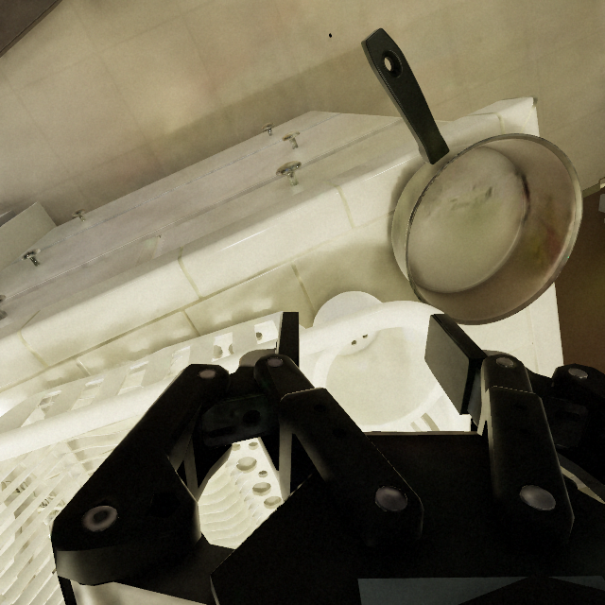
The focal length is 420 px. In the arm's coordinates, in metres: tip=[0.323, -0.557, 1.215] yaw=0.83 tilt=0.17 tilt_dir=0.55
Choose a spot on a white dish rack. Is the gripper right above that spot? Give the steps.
White dish rack: at (77, 420)
Going straight down, the gripper lands at: (232, 139)
Offset right in the picture ≈ -0.156 m
Offset up in the picture ≈ -0.117 m
Picture right, in the arm's axes = (cos(yaw), sin(yaw)) = (cos(0.83), sin(0.83)) = (0.675, 0.738)
Picture up, in the arm's axes = (-sin(yaw), cos(yaw)) = (-0.738, 0.675)
Move = offset right × picture right + offset up × picture up = -0.156 × (0.675, 0.738) + (-0.117) × (-0.738, 0.675) = (-0.019, -0.194) m
New position = tip + move = (0.323, -0.557) + (-0.019, -0.194) = (0.304, -0.751) m
Distance to move = √((-0.019)² + (-0.194)²) = 0.195 m
Lined up (within 0.02 m)? 0.195 ≥ 0.02, so no
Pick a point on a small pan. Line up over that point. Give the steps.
Small pan: at (515, 192)
Going straight down, the gripper lands at: (232, 139)
Offset right in the picture ≈ 0.229 m
Offset up in the picture ≈ 0.015 m, ignoring height (the point only appears below the landing spot because of the viewpoint)
Picture right, in the arm's axes = (cos(yaw), sin(yaw)) = (cos(0.83), sin(0.83)) = (0.675, 0.738)
Picture up, in the arm's axes = (-sin(yaw), cos(yaw)) = (-0.738, 0.675)
Move = offset right × picture right + offset up × picture up = 0.229 × (0.675, 0.738) + 0.015 × (-0.738, 0.675) = (0.144, 0.179) m
New position = tip + move = (0.323, -0.557) + (0.144, 0.179) = (0.467, -0.378) m
Distance to move = √(0.144² + 0.179²) = 0.230 m
Lined up before moving (within 0.02 m)? 0.230 ≥ 0.02, so no
